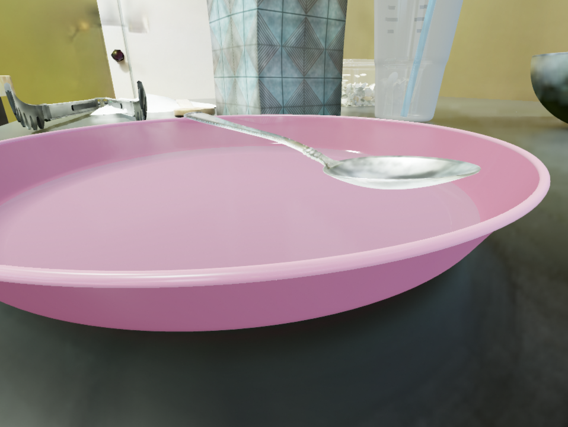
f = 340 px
Operator: Less than 30cm between the lens and the silver spoon at (356, 170)?
1. Yes 2. No
Robot: 1
Operator: Let me check the distance from the silver spoon at (356, 170) to point (40, 349).
1. 8.5cm 2. 12.1cm 3. 6.0cm
Robot: 2
Operator: How far are point (507, 130) and point (332, 10) from each other?
1. 20.9cm 2. 38.6cm
Robot: 1
Operator: Point (332, 10) vs point (564, 291): is the first one nearer the camera?
1. No 2. Yes
Robot: 1
Operator: Calculate the distance from point (262, 64) to point (83, 417).
1. 60.0cm 2. 32.5cm
Robot: 2
Operator: I'd like the distance from the camera to point (507, 130).
1. 139.3cm 2. 63.5cm 3. 28.9cm 4. 13.2cm
Robot: 3
Operator: What is the true 3D distance from point (518, 93) to point (564, 291)?
1. 50.1cm 2. 71.6cm
Robot: 2
